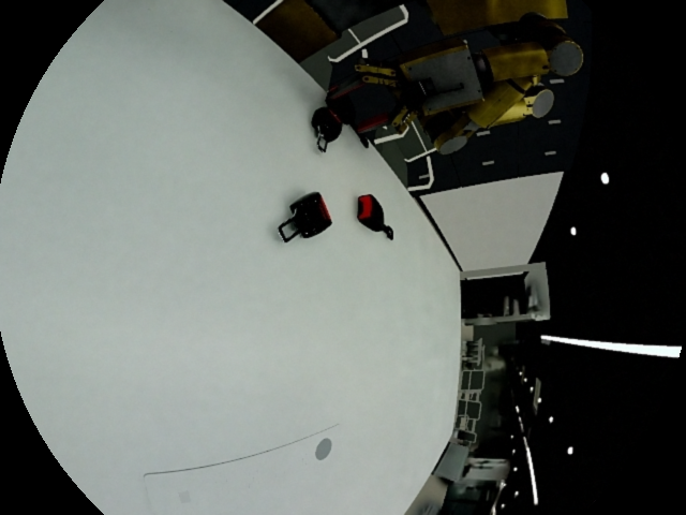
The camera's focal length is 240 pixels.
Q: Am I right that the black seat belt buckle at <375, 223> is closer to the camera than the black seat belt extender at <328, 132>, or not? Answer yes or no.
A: no
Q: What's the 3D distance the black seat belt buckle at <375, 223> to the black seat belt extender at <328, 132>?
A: approx. 18 cm
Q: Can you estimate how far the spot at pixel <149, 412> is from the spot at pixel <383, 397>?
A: approx. 44 cm
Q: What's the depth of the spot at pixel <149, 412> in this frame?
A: approx. 12 cm
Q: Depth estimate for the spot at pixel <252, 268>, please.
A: approx. 24 cm
